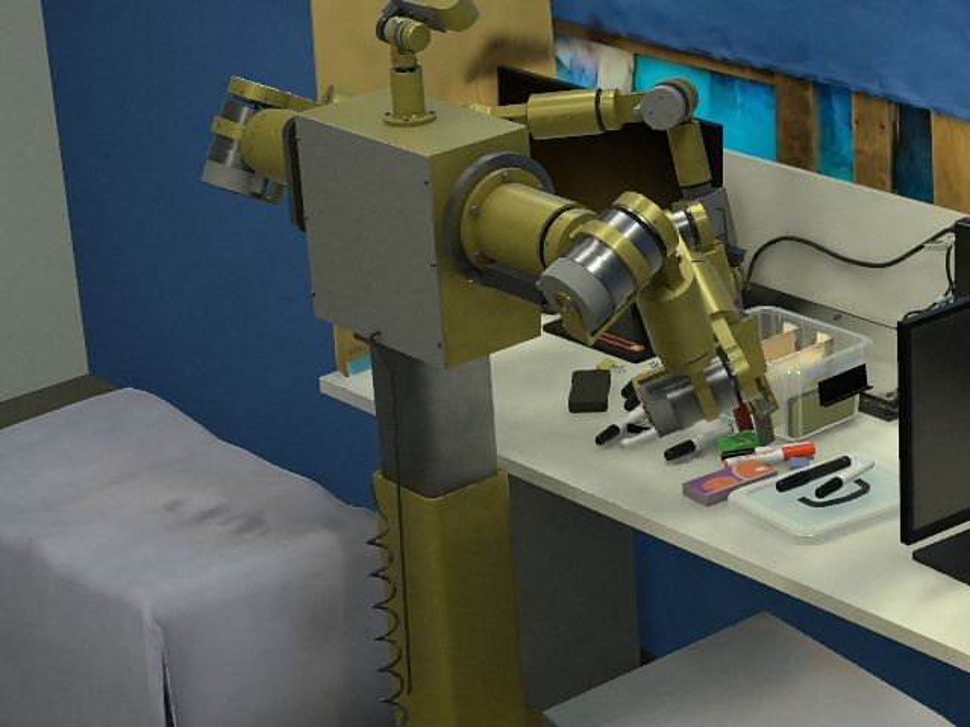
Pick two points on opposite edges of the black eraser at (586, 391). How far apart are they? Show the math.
Physical span ~ 5.9 cm
Edges: (569, 391), (608, 391)
Span in the image = 608 - 569 = 39 px
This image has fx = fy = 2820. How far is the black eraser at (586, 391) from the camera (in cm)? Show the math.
Distance = focal length * physical span / span in the image = 2820 * 5.9 / 39 = 426.6 cm
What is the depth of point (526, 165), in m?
3.61
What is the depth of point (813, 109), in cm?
432.1
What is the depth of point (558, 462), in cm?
408.7
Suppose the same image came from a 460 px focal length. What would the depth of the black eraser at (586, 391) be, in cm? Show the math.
Distance = focal length * physical span / span in the image = 460 * 5.9 / 39 = 69.6 cm
